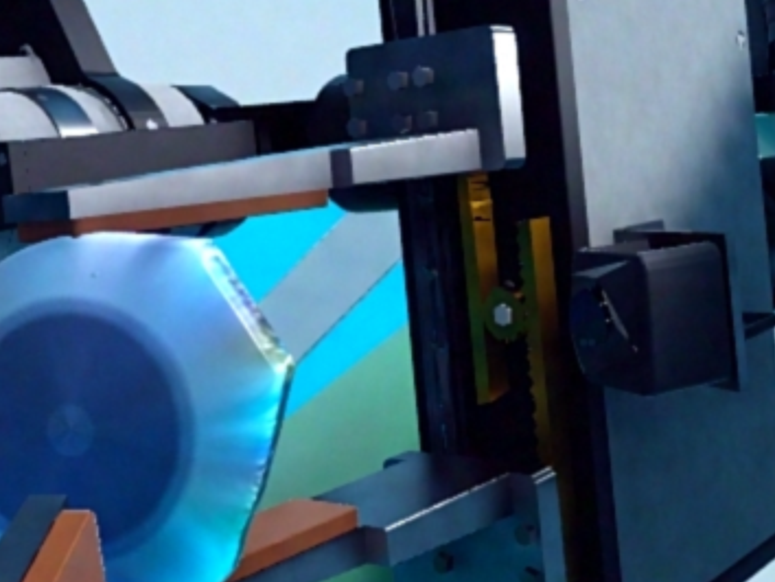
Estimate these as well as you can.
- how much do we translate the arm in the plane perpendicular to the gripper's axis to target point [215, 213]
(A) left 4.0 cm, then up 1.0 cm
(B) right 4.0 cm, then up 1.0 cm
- (A)
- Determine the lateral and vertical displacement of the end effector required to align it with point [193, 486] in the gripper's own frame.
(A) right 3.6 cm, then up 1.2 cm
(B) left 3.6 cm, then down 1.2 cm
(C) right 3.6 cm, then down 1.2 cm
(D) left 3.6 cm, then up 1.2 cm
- (B)
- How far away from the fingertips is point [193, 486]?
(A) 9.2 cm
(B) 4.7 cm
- (B)
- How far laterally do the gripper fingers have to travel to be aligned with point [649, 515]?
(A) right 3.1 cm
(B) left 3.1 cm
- (A)
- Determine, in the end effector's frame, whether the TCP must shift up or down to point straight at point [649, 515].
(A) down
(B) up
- (A)
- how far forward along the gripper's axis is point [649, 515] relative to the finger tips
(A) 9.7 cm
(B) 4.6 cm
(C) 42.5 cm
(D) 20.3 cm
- (A)
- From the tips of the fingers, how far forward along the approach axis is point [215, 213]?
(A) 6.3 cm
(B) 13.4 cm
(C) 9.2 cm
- (A)
